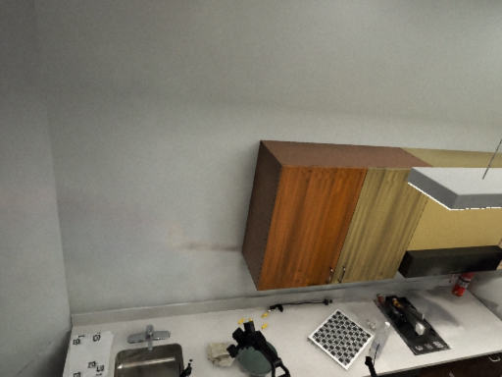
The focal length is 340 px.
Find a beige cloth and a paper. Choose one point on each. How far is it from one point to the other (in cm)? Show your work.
Beige cloth: pixel (218, 357), depth ≈ 204.2 cm
Paper: pixel (83, 359), depth ≈ 192.4 cm
Gap in the image plane ≈ 74.4 cm
Depth gap = 204.2 - 192.4 = 11.8 cm
Straight-line distance = sqrt(gap in the image plane^2 + depth gap^2) = sqrt(74.4^2 + 11.8^2) = 75.3 cm
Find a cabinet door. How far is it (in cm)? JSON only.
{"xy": [378, 221], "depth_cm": 191.8}
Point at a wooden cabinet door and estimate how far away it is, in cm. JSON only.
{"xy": [318, 243], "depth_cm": 187.1}
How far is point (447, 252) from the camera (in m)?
2.156
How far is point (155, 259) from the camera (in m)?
2.054
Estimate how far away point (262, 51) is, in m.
1.662
